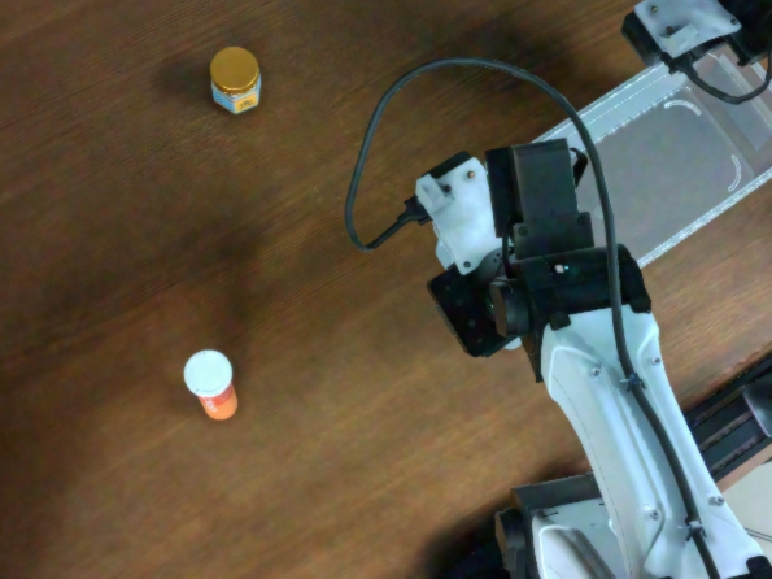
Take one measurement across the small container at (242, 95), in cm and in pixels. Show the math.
Actual size ~ 4.0 cm
Opposite edges: (214, 97), (259, 95)
Size in pixels = sqrt((259 - 214)**2 + (97 - 95)**2) = 45 px
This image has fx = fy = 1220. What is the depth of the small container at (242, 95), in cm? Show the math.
Distance = focal length * actual size / size in pixels = 1220 * 4.0 / 45 = 108.4 cm
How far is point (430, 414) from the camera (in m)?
1.029
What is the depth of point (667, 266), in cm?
109.2
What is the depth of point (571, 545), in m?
0.777
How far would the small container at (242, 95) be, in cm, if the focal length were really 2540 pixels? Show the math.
Distance = focal length * actual size / size in pixels = 2540 * 4.0 / 45 = 225.8 cm
